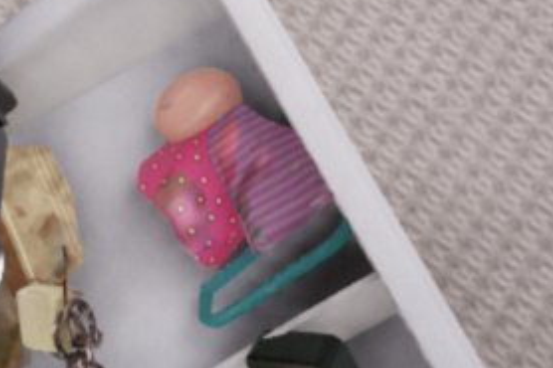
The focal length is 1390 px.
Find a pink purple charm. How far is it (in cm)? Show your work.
Location: (243, 152)
Opposite edges: (167, 85), (282, 286)
Span in pixels = √((282 − 167)² + (286 − 85)²) = 232 px
Real span ≈ 5.5 cm
Depth = focal length × real span / span in pixels = 1390 × 5.5 / 232 = 33.0 cm
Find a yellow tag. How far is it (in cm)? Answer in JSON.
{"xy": [30, 307], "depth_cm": 31.3}
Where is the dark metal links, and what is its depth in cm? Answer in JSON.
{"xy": [84, 339], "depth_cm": 28.9}
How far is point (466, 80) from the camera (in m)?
0.521
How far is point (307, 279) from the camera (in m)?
0.322
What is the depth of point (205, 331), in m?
0.325
